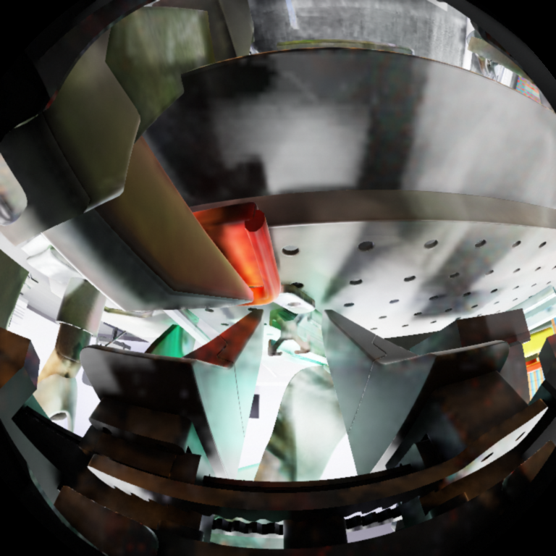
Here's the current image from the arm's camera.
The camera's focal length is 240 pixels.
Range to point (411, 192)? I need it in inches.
2.6 inches
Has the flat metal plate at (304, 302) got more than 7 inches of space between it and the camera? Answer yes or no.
no
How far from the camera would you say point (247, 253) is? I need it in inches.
2.8 inches
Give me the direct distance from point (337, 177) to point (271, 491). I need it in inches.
3.2 inches
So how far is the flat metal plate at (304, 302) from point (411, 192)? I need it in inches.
2.5 inches
